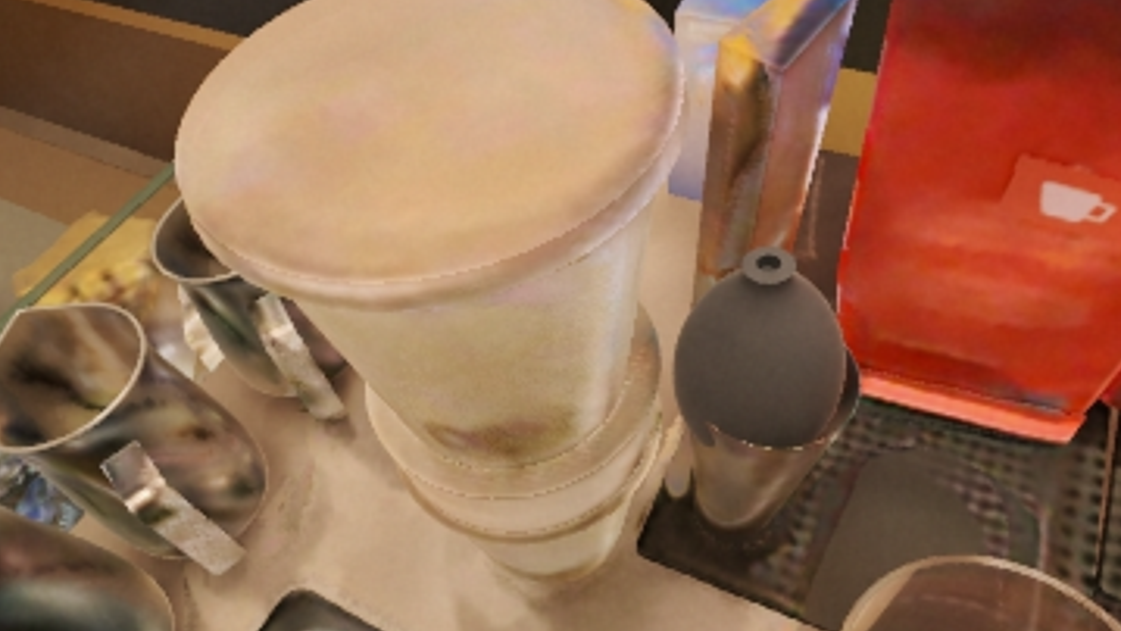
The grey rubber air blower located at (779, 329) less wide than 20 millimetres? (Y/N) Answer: N
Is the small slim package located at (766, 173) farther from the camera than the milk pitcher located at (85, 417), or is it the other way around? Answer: the milk pitcher
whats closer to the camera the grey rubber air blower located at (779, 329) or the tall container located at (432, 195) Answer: the tall container
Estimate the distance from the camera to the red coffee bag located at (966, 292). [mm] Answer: approx. 251 millimetres
